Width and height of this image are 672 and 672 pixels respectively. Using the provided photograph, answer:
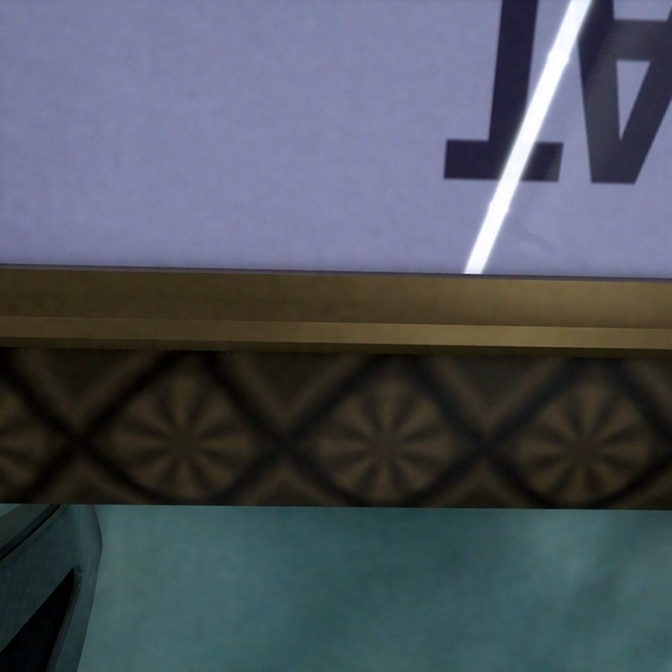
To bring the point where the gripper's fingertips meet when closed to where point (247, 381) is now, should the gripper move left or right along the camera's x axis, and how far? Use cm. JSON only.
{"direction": "left", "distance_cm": 2.1}

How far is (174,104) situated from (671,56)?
48 mm

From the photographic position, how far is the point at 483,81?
54mm

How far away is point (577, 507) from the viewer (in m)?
0.062

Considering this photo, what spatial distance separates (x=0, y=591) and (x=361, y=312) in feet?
0.157

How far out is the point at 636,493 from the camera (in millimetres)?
61

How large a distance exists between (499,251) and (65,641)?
2.90 inches

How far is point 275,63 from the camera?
0.053 meters

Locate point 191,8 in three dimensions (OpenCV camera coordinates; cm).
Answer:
(-1.3, -3.0, 5.1)

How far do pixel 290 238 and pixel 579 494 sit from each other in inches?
1.64

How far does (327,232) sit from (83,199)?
0.081 ft

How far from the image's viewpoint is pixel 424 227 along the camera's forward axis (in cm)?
5.8

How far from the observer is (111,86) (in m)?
0.053

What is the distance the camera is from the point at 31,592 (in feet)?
0.211

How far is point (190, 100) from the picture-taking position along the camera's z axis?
0.176 ft

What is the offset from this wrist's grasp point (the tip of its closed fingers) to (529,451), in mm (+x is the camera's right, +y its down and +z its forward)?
(8, -17, -27)

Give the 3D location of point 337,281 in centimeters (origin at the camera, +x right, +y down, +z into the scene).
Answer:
(0.0, -0.6, 5.7)

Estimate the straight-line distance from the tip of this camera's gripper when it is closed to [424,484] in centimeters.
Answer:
2.9

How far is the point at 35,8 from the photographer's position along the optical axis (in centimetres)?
5.1

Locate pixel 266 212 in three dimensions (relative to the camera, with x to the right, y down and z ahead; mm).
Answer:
(-7, -13, 57)
